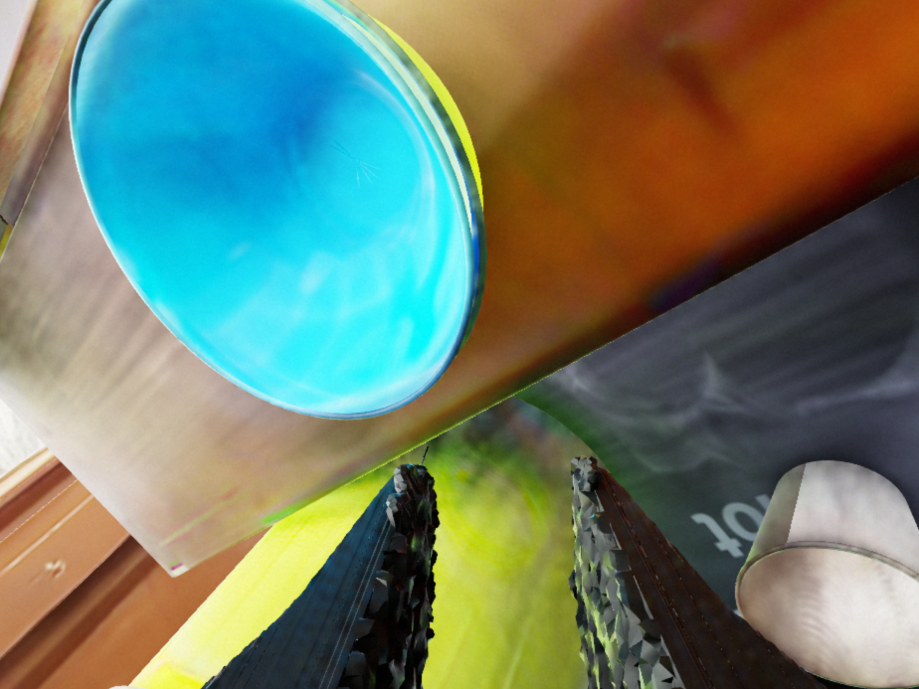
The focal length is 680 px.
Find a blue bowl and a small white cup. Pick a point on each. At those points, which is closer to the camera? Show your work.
Blue bowl: pixel (265, 116), depth ≈ 20.5 cm
Small white cup: pixel (822, 528), depth ≈ 31.6 cm
Compare the depths: 20.5 < 31.6
Closer to the camera: blue bowl
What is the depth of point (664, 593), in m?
0.062
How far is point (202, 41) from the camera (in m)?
0.178
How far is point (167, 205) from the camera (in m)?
0.204
